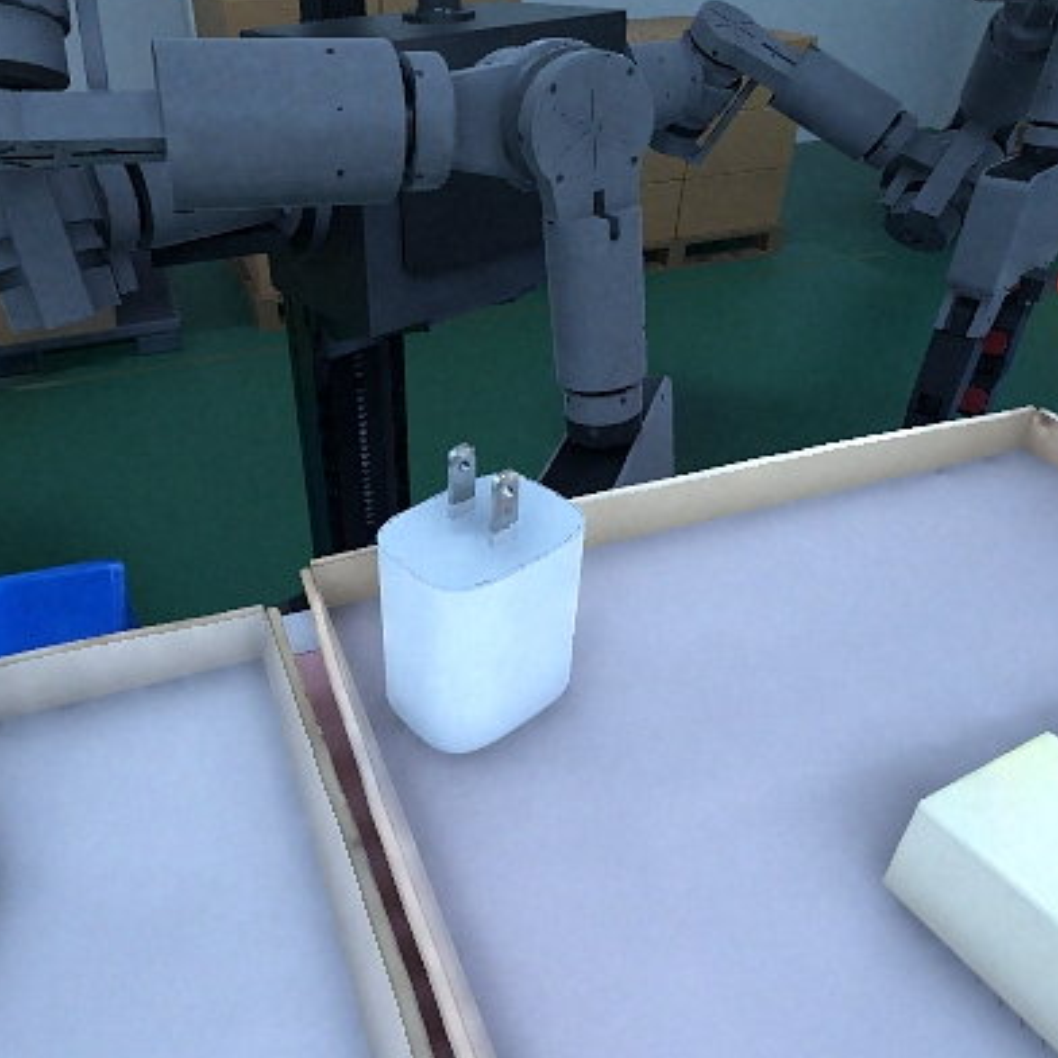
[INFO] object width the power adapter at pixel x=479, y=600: 4.2 cm
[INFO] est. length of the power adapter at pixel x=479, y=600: 6.0 cm
